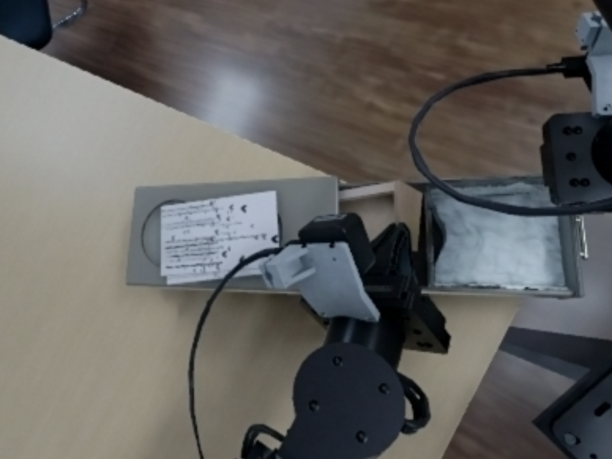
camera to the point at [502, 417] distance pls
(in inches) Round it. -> 44
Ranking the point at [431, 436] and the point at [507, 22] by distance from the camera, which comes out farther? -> point at [507, 22]
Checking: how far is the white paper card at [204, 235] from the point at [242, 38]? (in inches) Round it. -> 48
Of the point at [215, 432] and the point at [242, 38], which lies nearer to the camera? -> point at [215, 432]
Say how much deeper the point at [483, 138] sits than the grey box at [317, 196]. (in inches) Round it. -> 31
